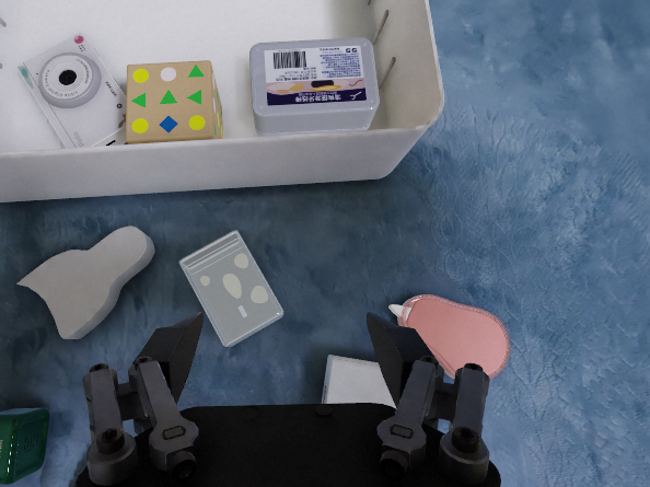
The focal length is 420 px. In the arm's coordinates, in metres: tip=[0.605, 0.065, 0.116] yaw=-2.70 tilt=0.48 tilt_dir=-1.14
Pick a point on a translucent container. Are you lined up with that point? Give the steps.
Translucent container: pixel (235, 298)
Going straight down, the gripper lands at: (283, 323)
Error right in the image ≈ -0.032 m
Error up in the image ≈ 0.014 m
Image right, in the arm's axes = (cos(yaw), sin(yaw)) = (cos(-2.70), sin(-2.70)) = (-0.904, -0.427)
Image up, in the arm's axes = (-sin(yaw), cos(yaw)) = (0.427, -0.904)
Move = error right · image right + error up · image up = -0.032 · (-0.904, -0.427) + 0.014 · (0.427, -0.904) = (0.035, 0.001) m
New position = tip + move = (0.605, 0.065) + (0.035, 0.001) = (0.640, 0.066) m
Length of the move = √(0.035² + 0.001²) = 0.035 m
Lined up (within 0.02 m)? 0.035 ≥ 0.02, so no
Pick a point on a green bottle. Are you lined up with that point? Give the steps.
Green bottle: pixel (19, 433)
Going straight down, the gripper lands at: (283, 323)
Error right in the image ≈ -0.158 m
Error up in the image ≈ -0.067 m
Image right, in the arm's axes = (cos(yaw), sin(yaw)) = (cos(-2.70), sin(-2.70)) = (-0.904, -0.427)
Image up, in the arm's axes = (-sin(yaw), cos(yaw)) = (0.427, -0.904)
Move = error right · image right + error up · image up = -0.158 · (-0.904, -0.427) + (-0.067) · (0.427, -0.904) = (0.114, 0.128) m
New position = tip + move = (0.605, 0.065) + (0.114, 0.128) = (0.719, 0.193) m
Length of the move = √(0.114² + 0.128²) = 0.171 m
Lined up (within 0.02 m)? 0.171 ≥ 0.02, so no
